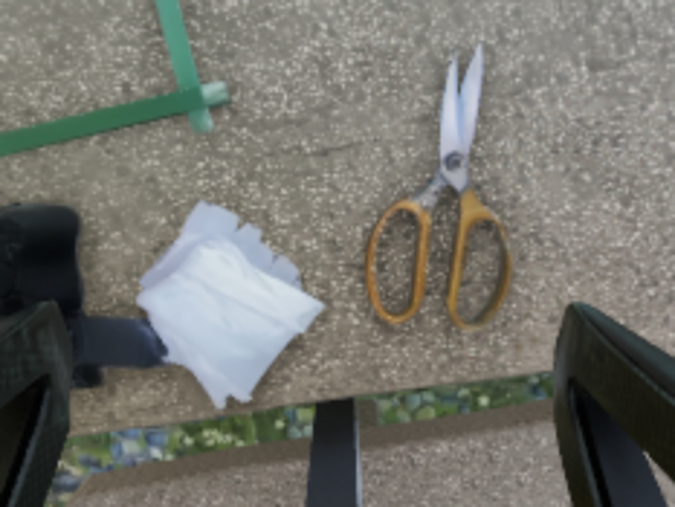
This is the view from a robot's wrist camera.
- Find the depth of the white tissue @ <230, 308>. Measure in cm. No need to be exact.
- 41cm from the camera.
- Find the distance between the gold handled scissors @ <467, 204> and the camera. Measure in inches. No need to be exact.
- Roughly 16in.
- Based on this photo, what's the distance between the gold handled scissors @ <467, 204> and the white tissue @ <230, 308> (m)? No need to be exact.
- It comes to 0.19m.
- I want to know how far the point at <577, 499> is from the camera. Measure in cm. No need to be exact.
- That's 9cm.
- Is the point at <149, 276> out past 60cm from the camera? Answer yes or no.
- No
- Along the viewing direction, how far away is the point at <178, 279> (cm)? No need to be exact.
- About 41cm.
